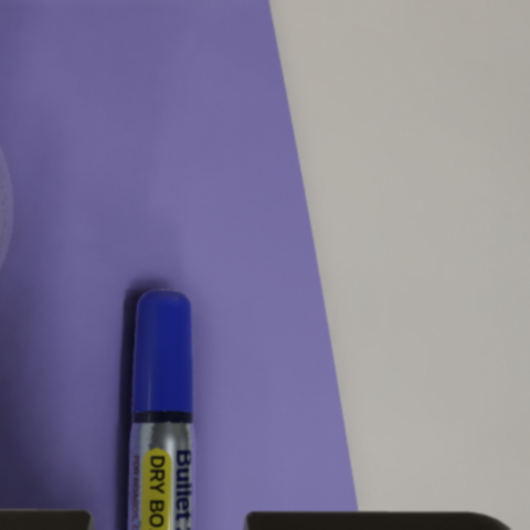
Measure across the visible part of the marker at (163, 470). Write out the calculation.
Real size ≈ 1.9 cm
Edges: (129, 470), (195, 470)
Size in the image = 195 - 129 = 66 px
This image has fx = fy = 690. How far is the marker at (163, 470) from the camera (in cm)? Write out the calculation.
Distance from the camera = focal length · real size / size in the image = 690 · 1.9 / 66 = 19.9 cm
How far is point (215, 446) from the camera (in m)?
0.215
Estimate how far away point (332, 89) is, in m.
0.263
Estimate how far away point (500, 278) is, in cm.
26.4
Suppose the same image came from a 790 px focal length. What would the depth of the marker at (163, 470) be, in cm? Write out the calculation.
Distance from the camera = focal length · real size / size in the image = 790 · 1.9 / 66 = 22.7 cm
